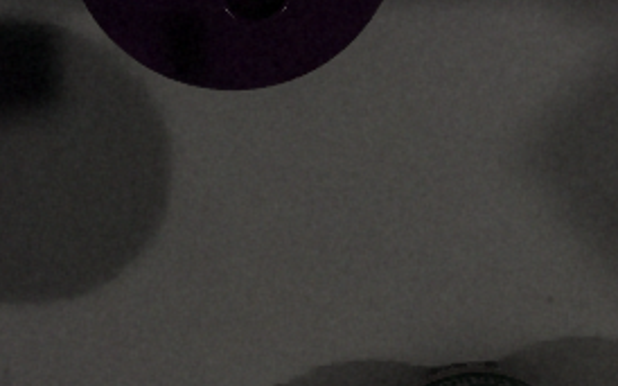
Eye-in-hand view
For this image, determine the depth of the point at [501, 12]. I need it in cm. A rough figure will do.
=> About 29 centimetres.
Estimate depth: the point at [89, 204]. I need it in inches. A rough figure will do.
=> About 12 inches from the camera.
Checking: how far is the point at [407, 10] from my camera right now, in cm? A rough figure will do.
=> Its depth is about 29 centimetres.
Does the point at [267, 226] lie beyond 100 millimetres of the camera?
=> yes
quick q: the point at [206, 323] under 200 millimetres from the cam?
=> no
